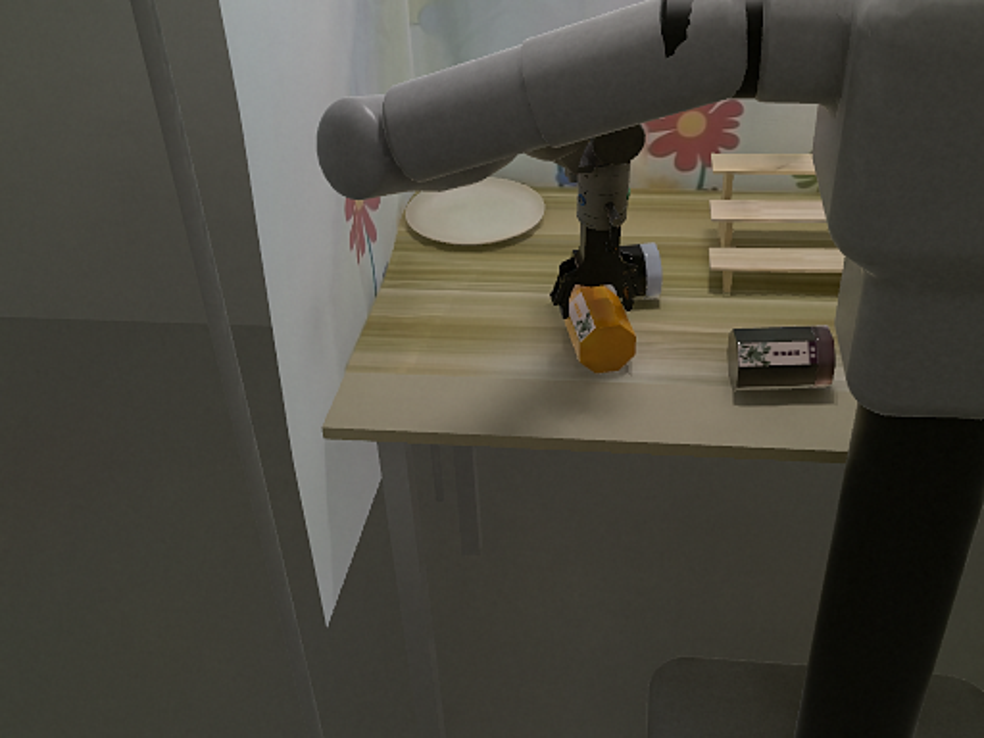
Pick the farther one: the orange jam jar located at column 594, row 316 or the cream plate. The cream plate
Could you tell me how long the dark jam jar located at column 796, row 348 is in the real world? 0.11 m
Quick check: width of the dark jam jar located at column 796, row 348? 0.07 m
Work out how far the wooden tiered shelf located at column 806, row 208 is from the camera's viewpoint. 1.48 m
